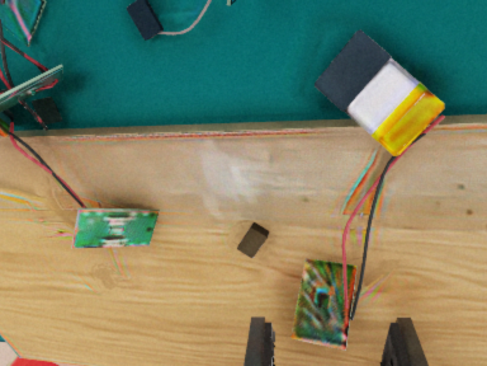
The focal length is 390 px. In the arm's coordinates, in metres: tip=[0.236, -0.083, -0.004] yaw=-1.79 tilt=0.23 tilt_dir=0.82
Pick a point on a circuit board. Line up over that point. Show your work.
Circuit board: pixel (0, 102)
Going straight down, the gripper lands at: (330, 334)
Offset right in the image ≈ -0.101 m
Offset up in the image ≈ 0.069 m
Image right, in the arm's axes = (cos(yaw), sin(yaw)) = (cos(-1.79), sin(-1.79)) = (-0.217, -0.976)
Image up, in the arm's axes = (-sin(yaw), cos(yaw)) = (0.976, -0.217)
Move = offset right × image right + offset up × image up = -0.101 × (-0.217, -0.976) + 0.069 × (0.976, -0.217) = (0.089, 0.084) m
New position = tip + move = (0.236, -0.083) + (0.089, 0.084) = (0.325, 0.001) m
Distance to move = √(0.089² + 0.084²) = 0.122 m
Lined up to begin with (within 0.02 m)? 0.122 ≥ 0.02, so no
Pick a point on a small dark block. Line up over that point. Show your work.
Small dark block: pixel (249, 248)
Going straight down, the gripper lands at: (330, 334)
Offset right in the image ≈ -0.031 m
Offset up in the image ≈ 0.018 m
Image right, in the arm's axes = (cos(yaw), sin(yaw)) = (cos(-1.79), sin(-1.79)) = (-0.217, -0.976)
Image up, in the arm's axes = (-sin(yaw), cos(yaw)) = (0.976, -0.217)
Move = offset right × image right + offset up × image up = -0.031 × (-0.217, -0.976) + 0.018 × (0.976, -0.217) = (0.024, 0.026) m
New position = tip + move = (0.236, -0.083) + (0.024, 0.026) = (0.260, -0.057) m
Distance to move = √(0.024² + 0.026²) = 0.035 m
Lined up to begin with (within 0.02 m)? 0.035 ≥ 0.02, so no
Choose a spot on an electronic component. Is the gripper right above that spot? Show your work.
Electronic component: pixel (368, 101)
Going straight down, the gripper lands at: (330, 334)
Offset right in the image ≈ 0.006 m
Offset up in the image ≈ 0.070 m
Image right, in the arm's axes = (cos(yaw), sin(yaw)) = (cos(-1.79), sin(-1.79)) = (-0.217, -0.976)
Image up, in the arm's axes = (-sin(yaw), cos(yaw)) = (0.976, -0.217)
Move = offset right × image right + offset up × image up = 0.006 × (-0.217, -0.976) + 0.070 × (0.976, -0.217) = (0.067, -0.021) m
New position = tip + move = (0.236, -0.083) + (0.067, -0.021) = (0.303, -0.104) m
Distance to move = √(0.067² + (-0.021)²) = 0.070 m
Lined up (within 0.02 m)? 0.070 ≥ 0.02, so no
